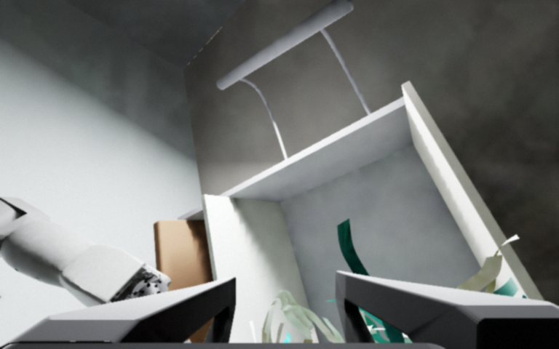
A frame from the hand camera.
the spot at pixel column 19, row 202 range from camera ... 53.2 cm
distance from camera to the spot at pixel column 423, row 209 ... 62.3 cm
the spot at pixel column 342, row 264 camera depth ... 71.7 cm
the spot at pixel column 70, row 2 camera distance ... 112.3 cm
